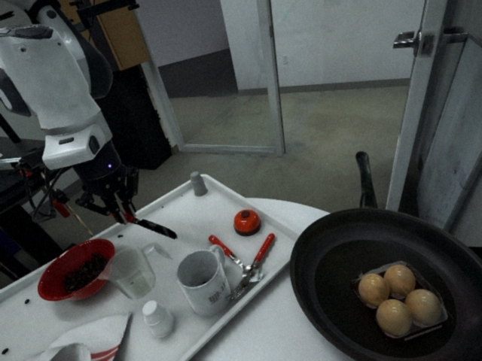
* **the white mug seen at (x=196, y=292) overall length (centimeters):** 12
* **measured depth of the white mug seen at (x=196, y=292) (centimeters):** 43
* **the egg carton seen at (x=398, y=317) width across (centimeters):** 10
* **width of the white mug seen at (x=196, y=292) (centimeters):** 8
